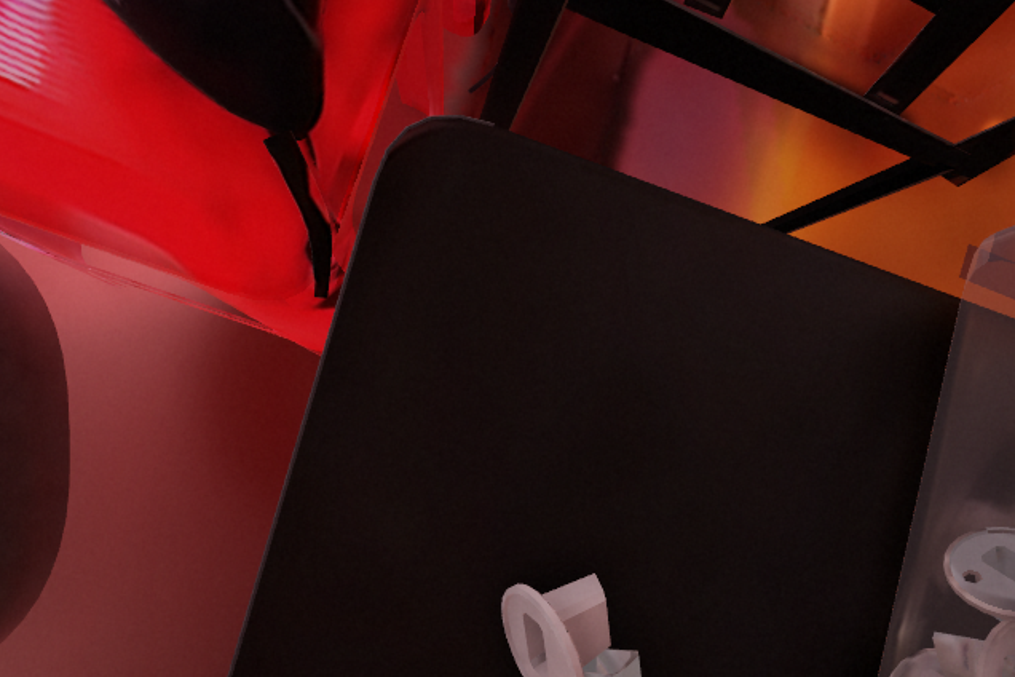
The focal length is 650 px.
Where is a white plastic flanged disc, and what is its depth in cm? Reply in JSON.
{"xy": [556, 639], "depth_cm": 15.1}
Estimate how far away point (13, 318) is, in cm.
64.2
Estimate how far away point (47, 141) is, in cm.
38.2
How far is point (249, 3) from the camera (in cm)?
37.0
